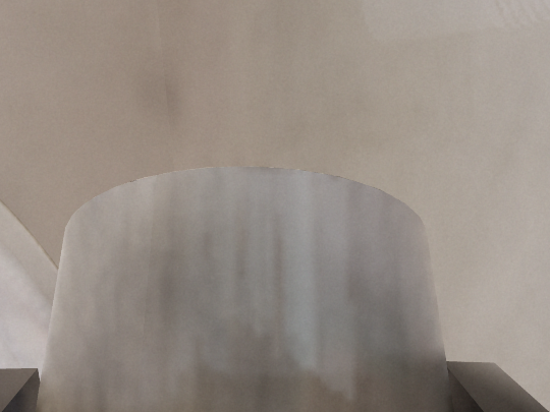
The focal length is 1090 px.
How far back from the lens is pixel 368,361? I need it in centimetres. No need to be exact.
9 cm.
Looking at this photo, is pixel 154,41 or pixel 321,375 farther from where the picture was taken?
Pixel 154,41.
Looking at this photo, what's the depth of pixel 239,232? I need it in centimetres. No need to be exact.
9 cm.
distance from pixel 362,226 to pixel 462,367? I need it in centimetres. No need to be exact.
2 cm.
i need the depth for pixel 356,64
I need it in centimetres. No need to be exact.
38 cm.
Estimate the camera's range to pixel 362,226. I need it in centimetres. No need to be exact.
10 cm.
